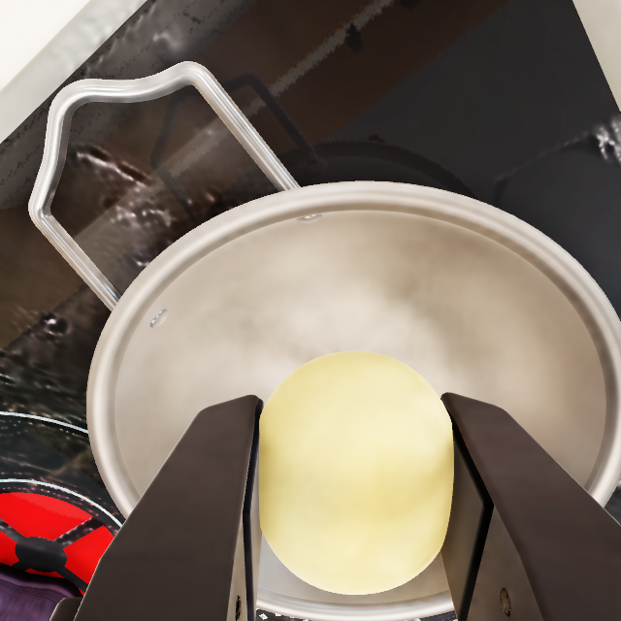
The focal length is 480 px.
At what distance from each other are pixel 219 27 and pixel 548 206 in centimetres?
7.3

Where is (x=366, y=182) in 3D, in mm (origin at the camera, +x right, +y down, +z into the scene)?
(8, -18, 68)

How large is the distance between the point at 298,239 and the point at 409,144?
0.029 meters

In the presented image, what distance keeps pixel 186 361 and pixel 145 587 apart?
5.7 centimetres

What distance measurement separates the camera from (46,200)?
0.073 metres

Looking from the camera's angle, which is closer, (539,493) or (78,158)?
(539,493)

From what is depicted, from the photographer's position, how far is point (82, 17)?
0.088 meters

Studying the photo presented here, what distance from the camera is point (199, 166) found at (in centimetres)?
9.8

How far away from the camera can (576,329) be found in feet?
0.271

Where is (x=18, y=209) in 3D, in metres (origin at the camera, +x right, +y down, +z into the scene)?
(-0.062, -0.022, 0.103)

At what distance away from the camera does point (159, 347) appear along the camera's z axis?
0.096m

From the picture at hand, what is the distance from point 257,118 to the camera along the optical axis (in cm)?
9.4

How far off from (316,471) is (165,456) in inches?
1.90

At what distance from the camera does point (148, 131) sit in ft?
0.314

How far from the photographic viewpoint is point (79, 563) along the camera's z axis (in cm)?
15.0

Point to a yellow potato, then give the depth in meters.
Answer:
(343, 489), 0.071 meters

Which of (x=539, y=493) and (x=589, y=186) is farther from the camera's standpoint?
(x=589, y=186)
